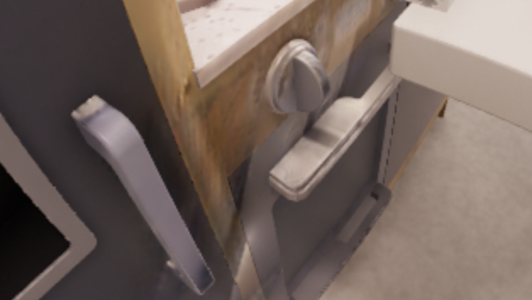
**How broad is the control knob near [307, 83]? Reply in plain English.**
Probably around 1.4 inches.

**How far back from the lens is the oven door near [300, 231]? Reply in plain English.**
18.6 inches or so.

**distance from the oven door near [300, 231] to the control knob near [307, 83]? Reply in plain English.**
About 10.1 inches.

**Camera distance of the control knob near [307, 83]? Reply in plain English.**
Somewhere near 10.6 inches.

